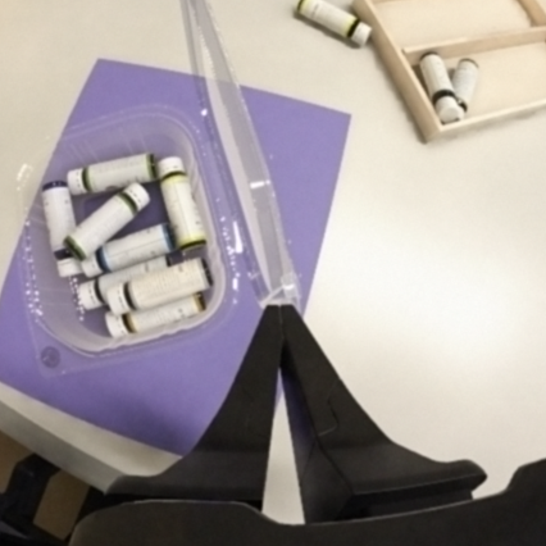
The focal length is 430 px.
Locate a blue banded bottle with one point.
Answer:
(58, 206)

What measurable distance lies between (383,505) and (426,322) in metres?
0.304

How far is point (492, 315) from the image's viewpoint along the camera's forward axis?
362 millimetres

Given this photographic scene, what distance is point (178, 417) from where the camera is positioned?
330mm

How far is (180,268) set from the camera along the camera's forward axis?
303 millimetres

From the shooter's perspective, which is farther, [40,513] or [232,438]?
[40,513]

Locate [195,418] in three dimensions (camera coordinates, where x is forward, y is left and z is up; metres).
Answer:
(0.331, 0.061, -0.118)

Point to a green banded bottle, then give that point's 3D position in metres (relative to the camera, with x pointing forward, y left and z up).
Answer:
(109,181), at (0.329, 0.134, 0.073)

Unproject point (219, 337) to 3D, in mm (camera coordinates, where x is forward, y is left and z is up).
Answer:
(341, 42, -52)

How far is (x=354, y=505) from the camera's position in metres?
0.072

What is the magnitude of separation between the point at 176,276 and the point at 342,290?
138mm

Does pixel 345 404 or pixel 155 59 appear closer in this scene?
pixel 345 404

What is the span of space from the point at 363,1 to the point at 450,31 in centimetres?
11.3

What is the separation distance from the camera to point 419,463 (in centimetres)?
7.5

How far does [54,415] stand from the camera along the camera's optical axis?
32.2 centimetres

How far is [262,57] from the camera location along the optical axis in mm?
381

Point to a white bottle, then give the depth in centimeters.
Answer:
(431, 67), 36.2 centimeters

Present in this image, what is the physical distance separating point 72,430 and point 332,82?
395 millimetres

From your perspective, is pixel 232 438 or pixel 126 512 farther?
pixel 232 438

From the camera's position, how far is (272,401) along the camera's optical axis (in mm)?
100
